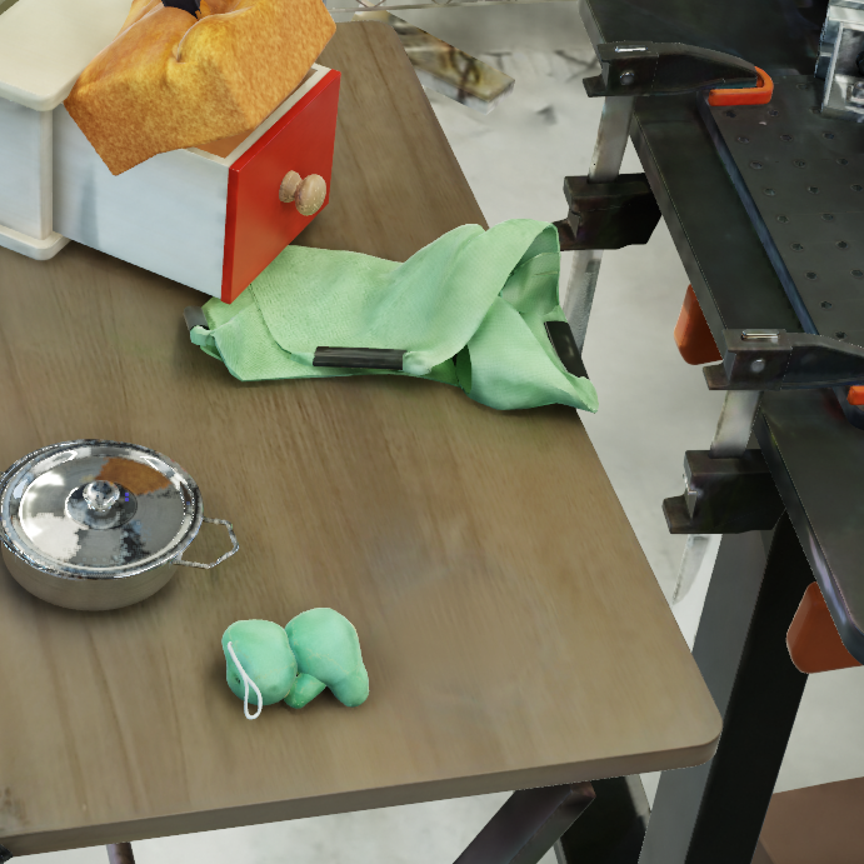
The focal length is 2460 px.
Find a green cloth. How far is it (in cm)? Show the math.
Location: (420, 300)
Endpoints: (206, 302), (564, 316)
Size in the image = √((564 − 206)² + (316 − 302)²) = 358 px
True size ≈ 19.6 cm
Depth = focal length × true size ÷ size in the image = 2460 × 19.6 ÷ 358 = 134.7 cm
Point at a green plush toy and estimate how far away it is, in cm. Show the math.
Location: (268, 663)
Endpoints: (226, 672), (361, 654)
Size in the image = √((361 − 226)² + (672 − 654)²) = 136 px
True size ≈ 6.3 cm
Depth = focal length × true size ÷ size in the image = 2460 × 6.3 ÷ 136 = 114.0 cm
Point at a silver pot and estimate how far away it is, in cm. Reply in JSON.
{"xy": [31, 577], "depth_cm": 118.0}
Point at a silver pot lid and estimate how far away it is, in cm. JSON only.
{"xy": [141, 507], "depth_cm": 119.3}
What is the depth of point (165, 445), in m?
1.276
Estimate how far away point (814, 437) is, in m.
1.225
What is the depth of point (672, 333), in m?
2.522
